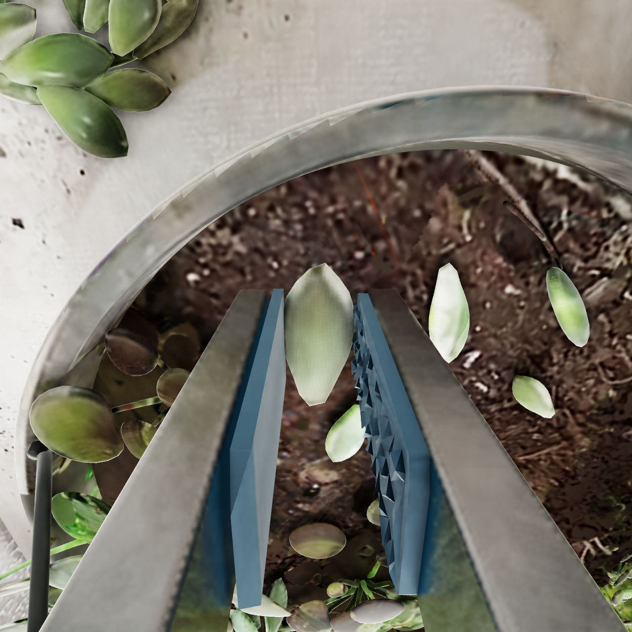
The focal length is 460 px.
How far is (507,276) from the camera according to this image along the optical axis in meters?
0.137

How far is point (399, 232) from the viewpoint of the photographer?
5.05 inches

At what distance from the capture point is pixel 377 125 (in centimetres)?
9.0

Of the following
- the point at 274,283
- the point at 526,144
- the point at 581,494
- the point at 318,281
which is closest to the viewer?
the point at 318,281

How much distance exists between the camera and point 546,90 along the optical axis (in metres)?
0.089

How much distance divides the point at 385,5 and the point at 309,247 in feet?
0.376

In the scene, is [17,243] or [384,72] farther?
[17,243]

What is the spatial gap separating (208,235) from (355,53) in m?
0.111

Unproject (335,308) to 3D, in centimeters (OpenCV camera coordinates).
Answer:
(0.4, -0.1, 8.9)

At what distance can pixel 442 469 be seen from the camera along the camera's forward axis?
0.134 feet

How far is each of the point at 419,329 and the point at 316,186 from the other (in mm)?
64

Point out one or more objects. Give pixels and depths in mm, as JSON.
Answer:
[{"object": "green succulent cutting", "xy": [89, 127], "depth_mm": 169}, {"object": "short loose leaf", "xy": [540, 400], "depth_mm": 151}, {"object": "slender loose leaf", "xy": [453, 335], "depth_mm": 137}, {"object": "small round leaf", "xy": [316, 546], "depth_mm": 181}]

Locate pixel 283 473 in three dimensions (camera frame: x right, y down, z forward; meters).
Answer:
(-0.012, 0.058, 0.171)

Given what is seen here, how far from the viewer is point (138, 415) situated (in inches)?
6.19

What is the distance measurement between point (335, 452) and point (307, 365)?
7.3 centimetres

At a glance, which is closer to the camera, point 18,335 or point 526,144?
point 526,144

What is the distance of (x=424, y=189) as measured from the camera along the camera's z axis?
0.404ft

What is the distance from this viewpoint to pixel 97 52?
0.535 feet
